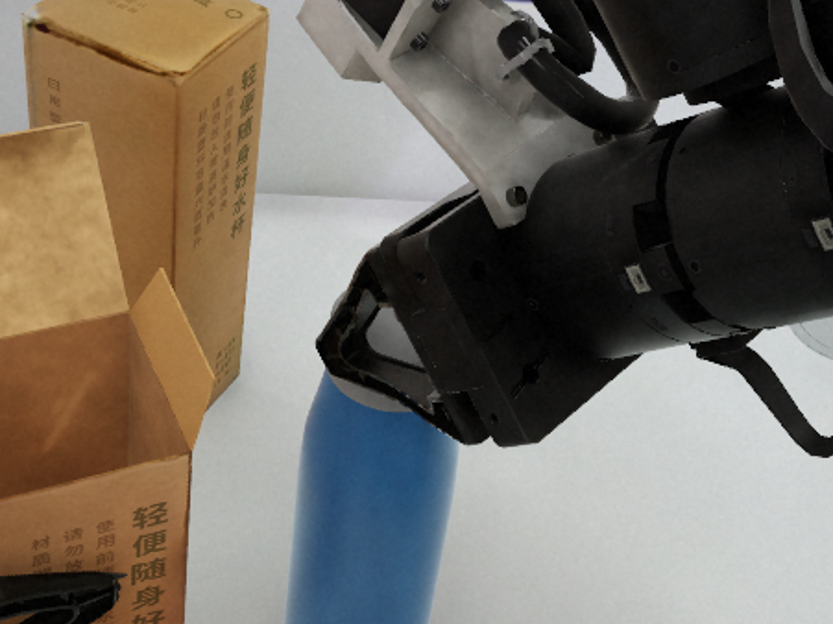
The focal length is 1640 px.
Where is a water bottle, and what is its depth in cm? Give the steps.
Location: (361, 549)
Edge pixels: (292, 542), (439, 570)
Apparent span = √((439 − 292)² + (570 − 542)²) = 150 px
True span ≈ 5.4 cm
Depth = focal length × true span / apparent span = 1640 × 5.4 / 150 = 59.0 cm
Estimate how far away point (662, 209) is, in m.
0.41
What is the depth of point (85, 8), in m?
0.62
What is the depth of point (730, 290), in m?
0.39
